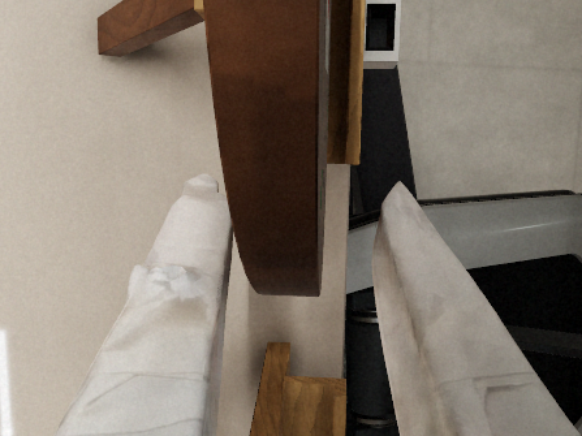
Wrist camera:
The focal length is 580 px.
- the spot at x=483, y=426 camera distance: 7.3 cm
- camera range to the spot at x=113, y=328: 8.4 cm
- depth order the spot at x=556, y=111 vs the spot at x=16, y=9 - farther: the spot at x=556, y=111
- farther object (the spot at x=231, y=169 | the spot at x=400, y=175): the spot at x=400, y=175
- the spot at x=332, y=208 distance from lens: 22.5 cm
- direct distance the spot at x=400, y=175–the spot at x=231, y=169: 106.0 cm
